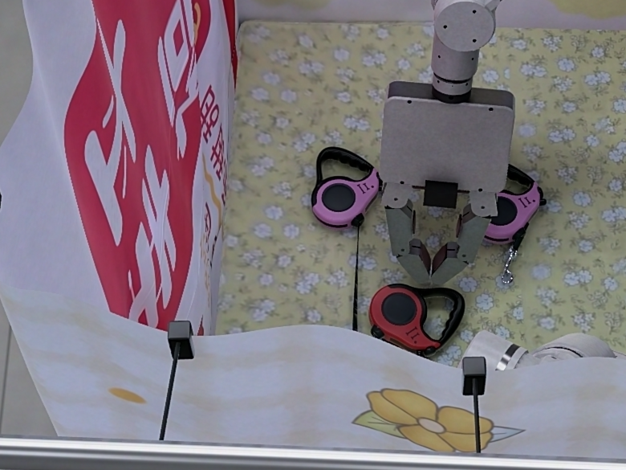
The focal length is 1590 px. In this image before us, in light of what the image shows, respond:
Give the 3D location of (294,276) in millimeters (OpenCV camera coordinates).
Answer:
(-25, 56, 2139)

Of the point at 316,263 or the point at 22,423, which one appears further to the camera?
the point at 22,423

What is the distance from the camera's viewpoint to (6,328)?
2.964 metres

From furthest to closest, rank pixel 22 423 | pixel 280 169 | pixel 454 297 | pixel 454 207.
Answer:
pixel 22 423, pixel 280 169, pixel 454 297, pixel 454 207

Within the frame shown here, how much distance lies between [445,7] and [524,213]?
1.769 ft

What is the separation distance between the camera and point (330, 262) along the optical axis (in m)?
2.149

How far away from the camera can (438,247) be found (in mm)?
2153

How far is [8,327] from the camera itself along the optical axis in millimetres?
2965

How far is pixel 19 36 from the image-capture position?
3317mm

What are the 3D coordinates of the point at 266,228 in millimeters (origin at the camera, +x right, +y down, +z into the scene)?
(-64, -9, 2180)

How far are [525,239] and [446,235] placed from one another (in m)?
0.107

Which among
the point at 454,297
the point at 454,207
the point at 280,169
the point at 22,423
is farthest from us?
the point at 22,423

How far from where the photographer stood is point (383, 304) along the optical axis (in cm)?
206.9

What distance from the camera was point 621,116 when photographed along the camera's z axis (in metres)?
2.251

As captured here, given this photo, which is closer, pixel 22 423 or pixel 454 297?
pixel 454 297

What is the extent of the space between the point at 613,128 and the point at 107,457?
4.865ft

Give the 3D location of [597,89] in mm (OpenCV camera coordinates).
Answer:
(409, -209, 2277)

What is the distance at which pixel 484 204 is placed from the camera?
6.395 feet

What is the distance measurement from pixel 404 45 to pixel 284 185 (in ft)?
0.973

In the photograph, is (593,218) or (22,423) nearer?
(593,218)

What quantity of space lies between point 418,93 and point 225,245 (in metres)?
0.425

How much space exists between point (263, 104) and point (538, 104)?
394 mm

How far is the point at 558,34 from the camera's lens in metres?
2.331
